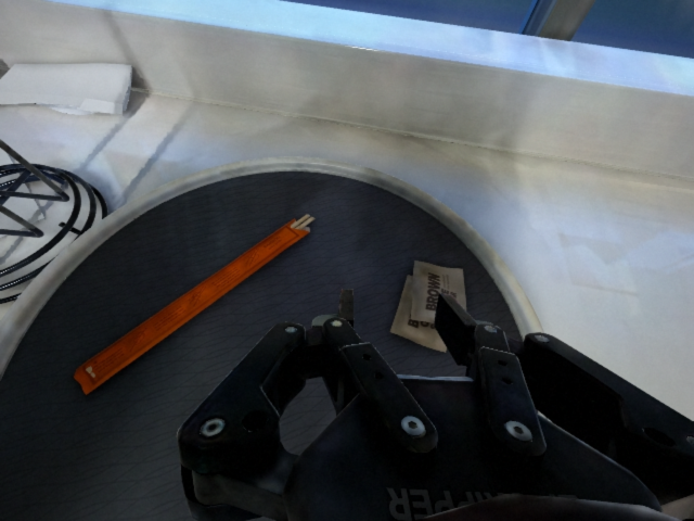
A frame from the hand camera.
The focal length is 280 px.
Range to the sugar packet at pixel (428,330)?
(1) 24.9 cm
(2) 16.3 cm
(3) 10.6 cm
(1)

What's the camera depth reading for the paper napkin at pixel (29,83)?
(1) 25.9 cm
(2) 15.9 cm
(3) 42.1 cm
(3)

Looking at this photo, what's the depth of the black wire holder at pixel (40,174)?
(1) 25.0 cm
(2) 11.7 cm
(1)

How much extra depth does the surface at (184,135) have over the surface at (68,346)?
(1) 8.5 cm
(2) 16.3 cm
(2)

Is the surface at (457,327) nearer the camera than the surface at (118,371), or is it the reverse?
(1) the surface at (118,371)
(2) the surface at (457,327)
(2)

Give me the range from the camera to the surface at (227,435).
(1) 12.3 cm
(2) 41.1 cm
(3) 22.5 cm
(4) 6.7 cm
(4)

